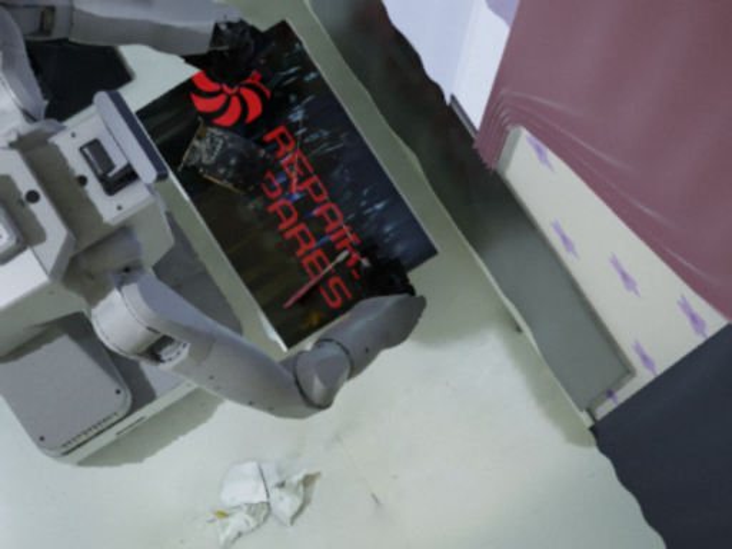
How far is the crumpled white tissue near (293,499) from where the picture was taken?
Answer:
4.4 meters
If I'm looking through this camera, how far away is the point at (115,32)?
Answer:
3.9 meters
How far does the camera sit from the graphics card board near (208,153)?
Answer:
4.4 meters
